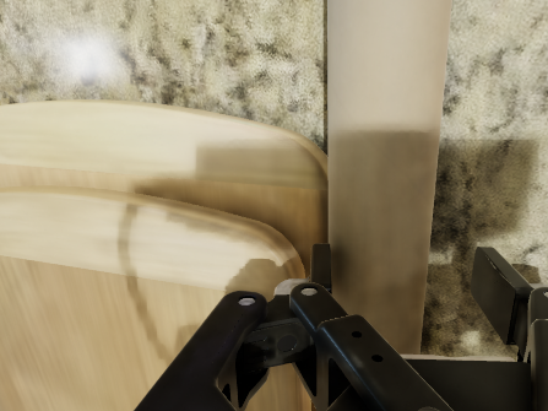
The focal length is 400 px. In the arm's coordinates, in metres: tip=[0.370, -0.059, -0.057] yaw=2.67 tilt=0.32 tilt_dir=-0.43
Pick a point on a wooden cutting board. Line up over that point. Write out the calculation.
Wooden cutting board: pixel (217, 150)
Spot straight below the gripper: (405, 243)
Error right in the picture ≈ -0.092 m
Error up in the picture ≈ 0.040 m
Picture right, in the arm's axes = (cos(yaw), sin(yaw)) = (cos(2.67), sin(2.67)) = (-0.891, 0.454)
Picture up, in the arm's axes = (-sin(yaw), cos(yaw)) = (-0.454, -0.891)
Move = error right * picture right + error up * picture up = -0.092 * (-0.891, 0.454) + 0.040 * (-0.454, -0.891) = (0.064, -0.077) m
New position = tip + move = (0.370, -0.059) + (0.064, -0.077) = (0.434, -0.136) m
Length of the move = sqrt(0.064^2 + (-0.077)^2) = 0.100 m
Lined up before moving (within 0.02 m)? 0.100 >= 0.02, so no
